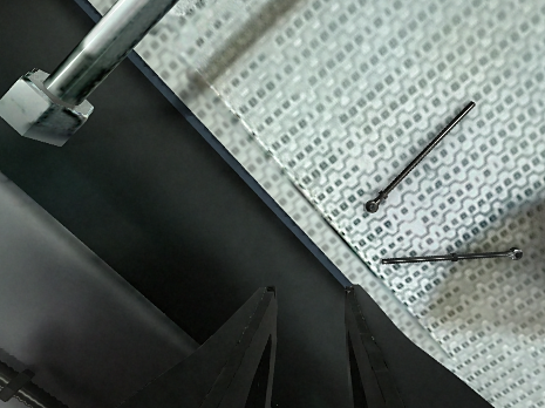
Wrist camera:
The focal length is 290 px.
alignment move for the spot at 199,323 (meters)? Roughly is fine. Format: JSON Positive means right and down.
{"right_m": -0.04, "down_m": 0.02}

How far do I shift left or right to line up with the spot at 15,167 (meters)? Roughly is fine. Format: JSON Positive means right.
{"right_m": -0.09}

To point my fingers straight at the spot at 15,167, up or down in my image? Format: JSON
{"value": "up"}

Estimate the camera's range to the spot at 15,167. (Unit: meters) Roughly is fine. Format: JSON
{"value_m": 0.09}

